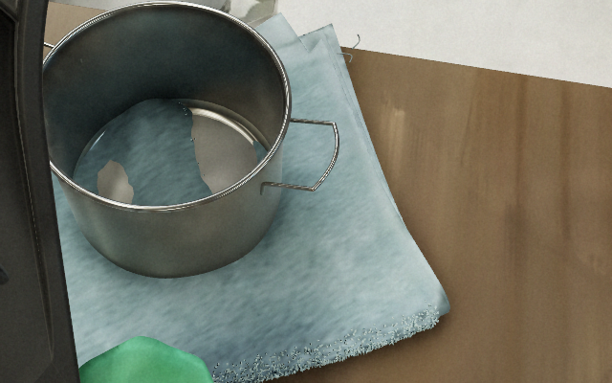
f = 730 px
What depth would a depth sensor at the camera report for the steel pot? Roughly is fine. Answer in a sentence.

The depth of the steel pot is 0.27 meters.

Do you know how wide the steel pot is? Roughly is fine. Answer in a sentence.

For the steel pot, the width is 0.10 meters.

